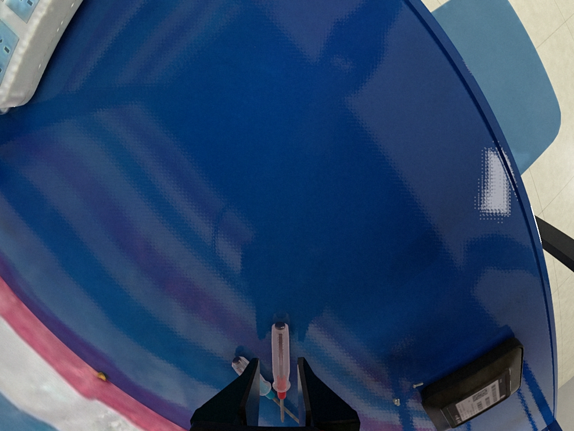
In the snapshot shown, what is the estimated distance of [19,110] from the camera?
13.4 cm

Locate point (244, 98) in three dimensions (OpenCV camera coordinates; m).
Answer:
(-0.021, -0.059, 0.138)

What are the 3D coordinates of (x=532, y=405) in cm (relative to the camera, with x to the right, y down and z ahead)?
(40.3, 31.1, 28.0)

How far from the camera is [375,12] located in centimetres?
12.0

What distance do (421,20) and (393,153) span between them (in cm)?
7.9

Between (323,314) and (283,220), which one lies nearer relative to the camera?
(283,220)

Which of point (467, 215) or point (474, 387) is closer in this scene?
point (467, 215)

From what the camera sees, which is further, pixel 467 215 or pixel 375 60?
pixel 467 215

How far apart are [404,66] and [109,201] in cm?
18.9

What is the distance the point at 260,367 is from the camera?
208 mm

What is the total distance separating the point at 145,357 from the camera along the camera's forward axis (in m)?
0.210

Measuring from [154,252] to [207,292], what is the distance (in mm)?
44

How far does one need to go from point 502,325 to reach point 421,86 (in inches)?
8.55

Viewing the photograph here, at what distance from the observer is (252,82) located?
0.135 metres

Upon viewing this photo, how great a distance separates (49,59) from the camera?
12.3 centimetres

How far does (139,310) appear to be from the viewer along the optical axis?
190 millimetres

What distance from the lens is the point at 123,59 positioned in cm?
12.8
